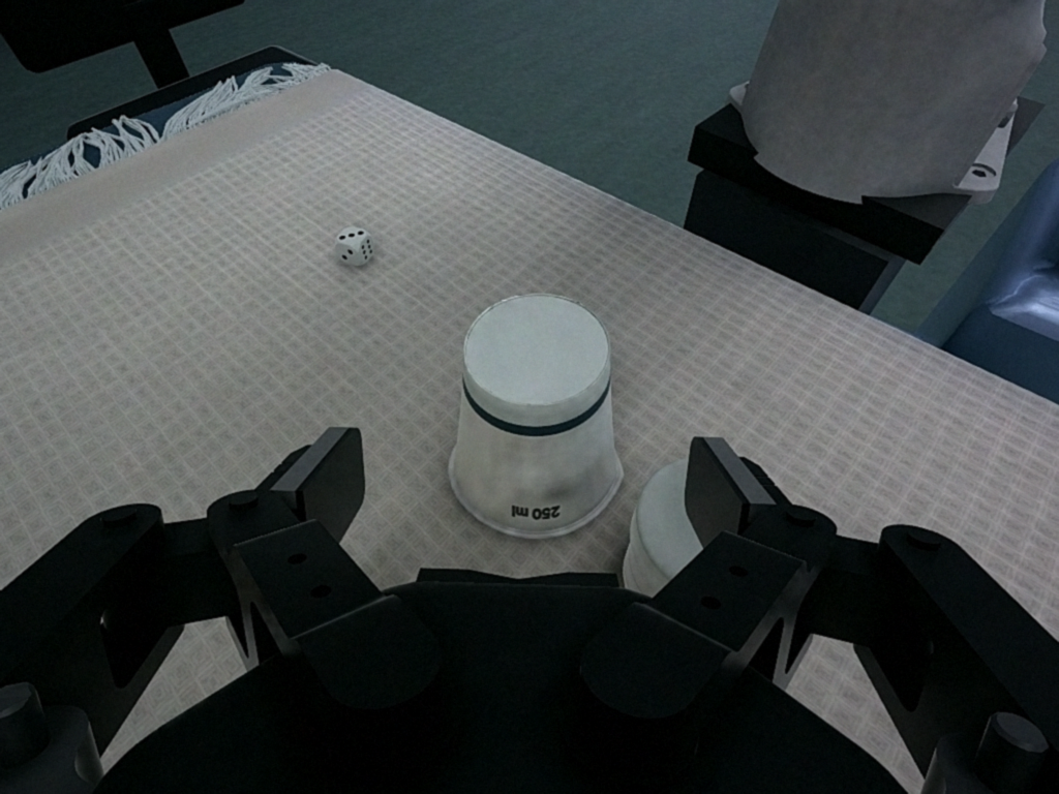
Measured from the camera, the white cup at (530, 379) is 19 cm away.
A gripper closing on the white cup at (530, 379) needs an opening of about 6 cm.
